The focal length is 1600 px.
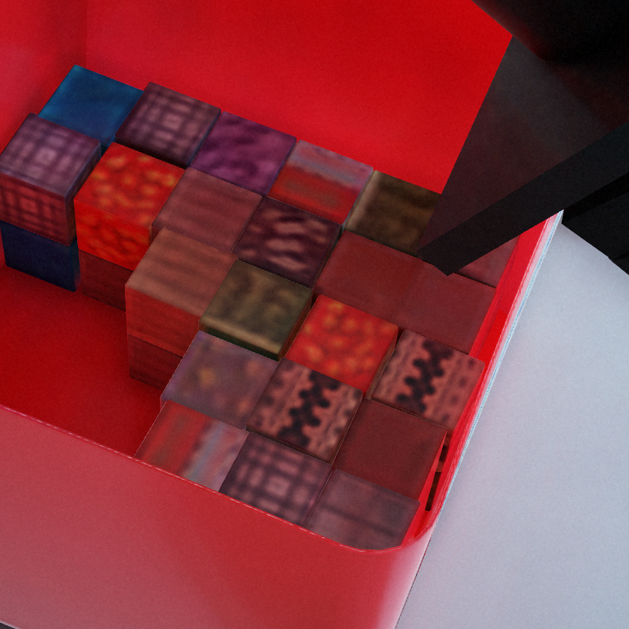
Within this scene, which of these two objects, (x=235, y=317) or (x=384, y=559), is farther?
(x=235, y=317)

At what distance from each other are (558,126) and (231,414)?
164 millimetres

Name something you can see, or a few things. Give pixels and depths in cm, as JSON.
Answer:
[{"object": "purple cube block", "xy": [246, 148], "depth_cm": 39.3}]

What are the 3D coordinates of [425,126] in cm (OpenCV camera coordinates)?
(2.6, -4.5, 38.3)

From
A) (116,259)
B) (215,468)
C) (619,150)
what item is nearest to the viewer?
(619,150)

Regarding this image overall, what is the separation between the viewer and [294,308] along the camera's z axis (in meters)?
0.367

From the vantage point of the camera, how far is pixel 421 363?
0.361 m

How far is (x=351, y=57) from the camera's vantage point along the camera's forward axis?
0.374 m

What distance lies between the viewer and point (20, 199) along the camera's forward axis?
1.277 ft

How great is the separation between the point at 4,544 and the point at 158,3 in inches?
5.47

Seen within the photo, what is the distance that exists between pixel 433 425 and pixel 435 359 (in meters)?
0.017

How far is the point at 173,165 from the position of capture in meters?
0.391

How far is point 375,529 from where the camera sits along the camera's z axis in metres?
0.337

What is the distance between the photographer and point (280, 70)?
0.387 meters

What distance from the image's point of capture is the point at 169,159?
390 mm

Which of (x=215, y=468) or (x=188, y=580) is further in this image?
(x=215, y=468)

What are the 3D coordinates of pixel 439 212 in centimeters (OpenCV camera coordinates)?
(1.7, -1.4, 21.9)

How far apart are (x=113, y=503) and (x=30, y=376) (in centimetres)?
12.2
